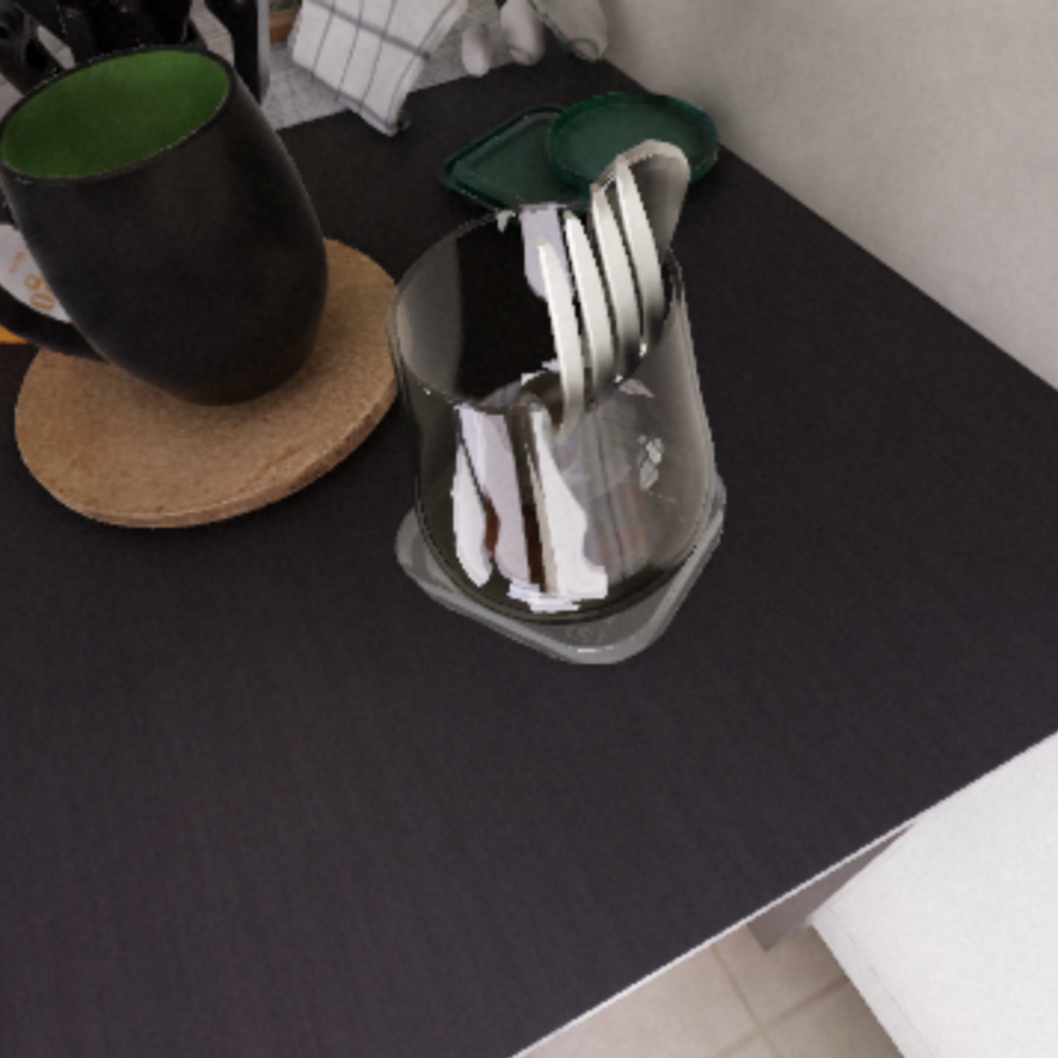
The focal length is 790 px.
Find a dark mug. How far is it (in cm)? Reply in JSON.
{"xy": [105, 203], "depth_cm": 25.2}
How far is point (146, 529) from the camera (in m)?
0.325
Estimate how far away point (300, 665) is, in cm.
28.1
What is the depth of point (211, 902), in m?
0.241
